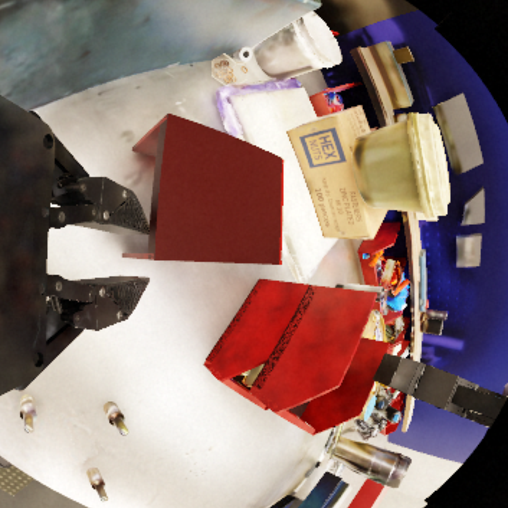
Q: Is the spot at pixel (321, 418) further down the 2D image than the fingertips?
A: yes
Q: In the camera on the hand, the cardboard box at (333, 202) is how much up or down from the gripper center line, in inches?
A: up by 3.1 inches
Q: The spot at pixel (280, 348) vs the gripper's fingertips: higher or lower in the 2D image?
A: lower
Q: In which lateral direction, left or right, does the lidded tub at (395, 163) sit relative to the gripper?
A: right
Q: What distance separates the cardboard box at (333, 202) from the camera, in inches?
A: ~13.4 inches
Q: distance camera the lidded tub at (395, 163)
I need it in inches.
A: ~9.0 inches
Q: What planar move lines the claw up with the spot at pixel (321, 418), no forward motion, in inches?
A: right by 6.6 inches, down by 6.8 inches
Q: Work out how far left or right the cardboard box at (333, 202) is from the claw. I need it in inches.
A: right by 7.9 inches
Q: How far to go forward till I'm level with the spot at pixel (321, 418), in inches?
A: ~2.4 inches
